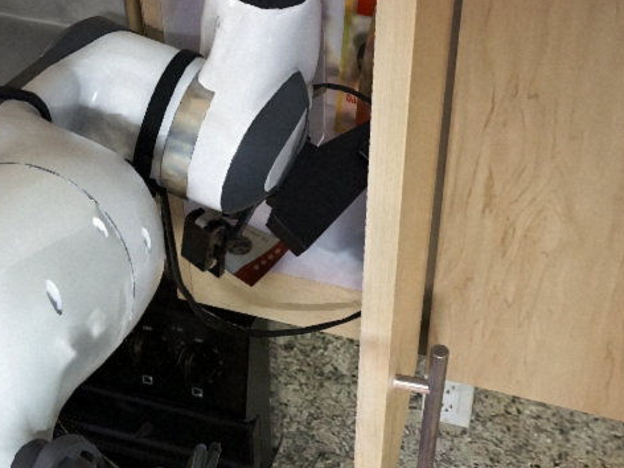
The range knob located at (200, 358) appears at a camera distance of 140cm.
In this image, the depth of the spot at pixel (58, 463) is roughly 41cm.
The spot at pixel (65, 185) is at a depth of 48cm.
The depth at the cabinet door located at (419, 99) is 58cm.
